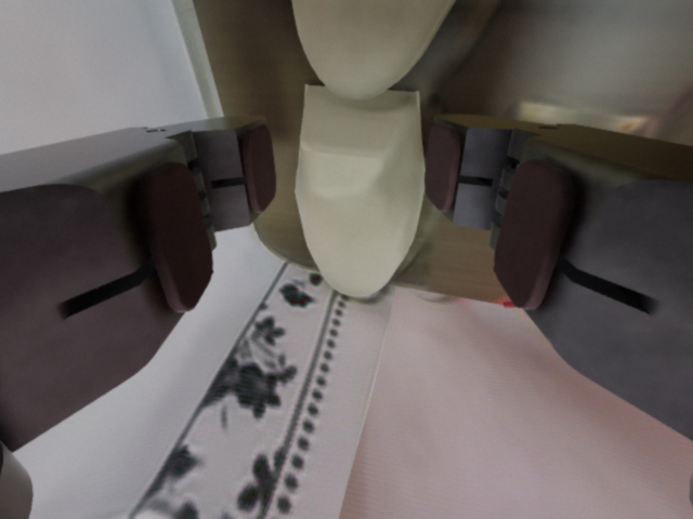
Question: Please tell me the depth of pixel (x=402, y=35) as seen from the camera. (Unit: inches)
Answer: 4.7 in.

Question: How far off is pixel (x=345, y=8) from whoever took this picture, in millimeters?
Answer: 114 mm.

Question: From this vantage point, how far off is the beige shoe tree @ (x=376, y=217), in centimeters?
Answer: 16.0 cm.

